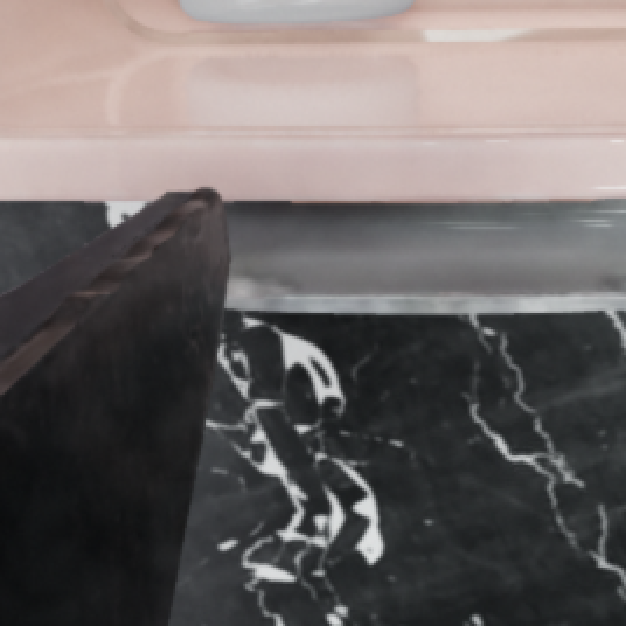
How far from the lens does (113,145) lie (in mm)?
222

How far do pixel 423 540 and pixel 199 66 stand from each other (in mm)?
180

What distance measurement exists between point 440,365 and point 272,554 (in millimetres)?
82

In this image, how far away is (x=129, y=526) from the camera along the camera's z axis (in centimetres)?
12.3

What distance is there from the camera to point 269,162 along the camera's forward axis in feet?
0.717

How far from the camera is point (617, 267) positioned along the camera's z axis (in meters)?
0.239

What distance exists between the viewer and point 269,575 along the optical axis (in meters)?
0.410

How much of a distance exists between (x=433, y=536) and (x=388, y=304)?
0.585ft

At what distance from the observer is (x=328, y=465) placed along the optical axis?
39.6 centimetres

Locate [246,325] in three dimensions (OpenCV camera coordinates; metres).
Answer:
(-0.019, 0.004, 0.386)

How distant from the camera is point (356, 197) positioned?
218 millimetres

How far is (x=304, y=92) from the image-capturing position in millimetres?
253

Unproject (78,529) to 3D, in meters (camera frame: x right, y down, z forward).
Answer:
(-0.019, 0.018, 0.109)

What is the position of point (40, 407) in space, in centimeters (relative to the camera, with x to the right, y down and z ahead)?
(-2.0, 0.7, 10.0)

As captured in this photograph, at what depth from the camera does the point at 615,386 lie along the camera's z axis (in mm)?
374
